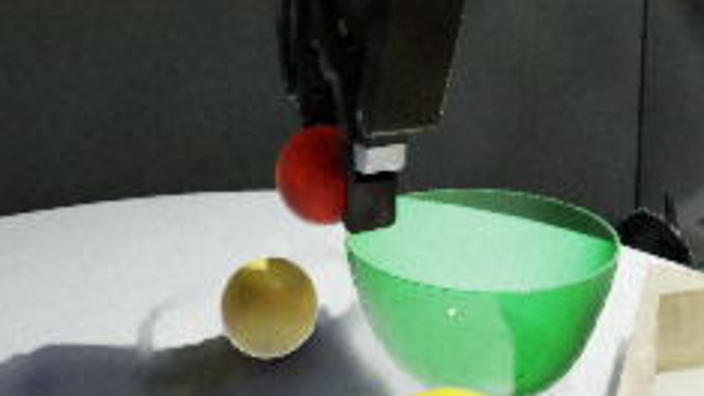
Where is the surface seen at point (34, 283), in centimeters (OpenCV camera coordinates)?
(-26.0, 6.3, 44.5)

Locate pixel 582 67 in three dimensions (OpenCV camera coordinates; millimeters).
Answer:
(853, -489, 1715)

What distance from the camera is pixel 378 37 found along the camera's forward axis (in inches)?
5.53

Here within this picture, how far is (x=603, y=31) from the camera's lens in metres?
1.773

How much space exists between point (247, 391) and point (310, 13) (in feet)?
0.696

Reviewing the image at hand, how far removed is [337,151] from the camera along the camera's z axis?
19.3cm

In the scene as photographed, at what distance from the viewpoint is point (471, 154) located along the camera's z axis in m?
1.385

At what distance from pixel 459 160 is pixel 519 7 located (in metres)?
0.513

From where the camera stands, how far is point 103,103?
31.33 inches

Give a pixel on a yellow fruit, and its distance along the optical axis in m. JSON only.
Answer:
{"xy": [280, 313], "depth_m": 0.303}

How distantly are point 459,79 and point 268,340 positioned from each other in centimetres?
111.6

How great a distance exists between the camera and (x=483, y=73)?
134.8 cm

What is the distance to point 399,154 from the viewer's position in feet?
0.587

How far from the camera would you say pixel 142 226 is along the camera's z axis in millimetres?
563

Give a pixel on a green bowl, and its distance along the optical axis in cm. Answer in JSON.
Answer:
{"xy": [441, 313], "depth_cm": 22.9}

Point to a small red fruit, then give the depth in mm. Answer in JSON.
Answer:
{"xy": [298, 187], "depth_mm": 193}
